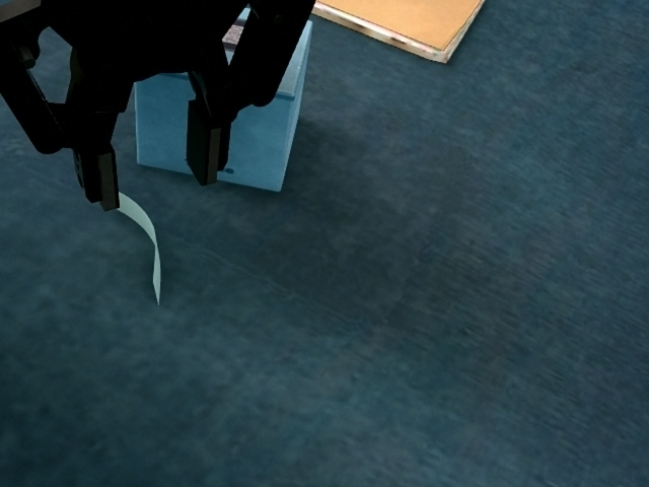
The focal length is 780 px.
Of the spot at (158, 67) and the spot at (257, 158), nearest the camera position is the spot at (158, 67).
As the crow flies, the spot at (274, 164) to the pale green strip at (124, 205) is 8.3 centimeters.
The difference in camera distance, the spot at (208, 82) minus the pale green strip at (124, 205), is -8.8 centimeters.
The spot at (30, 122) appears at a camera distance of 29.8 centimeters.
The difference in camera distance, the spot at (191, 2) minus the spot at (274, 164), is -13.3 centimeters.
